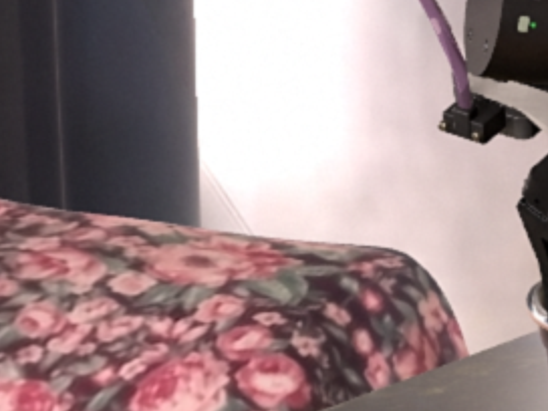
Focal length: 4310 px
Tell me the distance from the camera to the spot at pixel (498, 55). I need it in metres. Return JSON.
Answer: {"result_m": 1.76}
Tell me the distance from the camera to the spot at pixel (508, 41). I need it in metres. Return JSON.
Answer: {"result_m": 1.76}
Tell me the distance from the camera to the spot at pixel (472, 95). I need it in metres. Return JSON.
Answer: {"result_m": 1.89}
Tell me the distance from the camera to the spot at pixel (476, 389). I need it in metres. Return JSON.
Answer: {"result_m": 2.24}
Tell me the distance from the camera to the spot at pixel (538, 357). I need it in metres. Return JSON.
Answer: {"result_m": 2.30}
Tell me the distance from the camera to the spot at pixel (430, 407). I need it in metres. Return JSON.
Answer: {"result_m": 2.21}
How far is the spot at pixel (472, 95) located from the spot at pixel (538, 357)? I need it in metres. Return JSON.
Answer: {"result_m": 0.44}
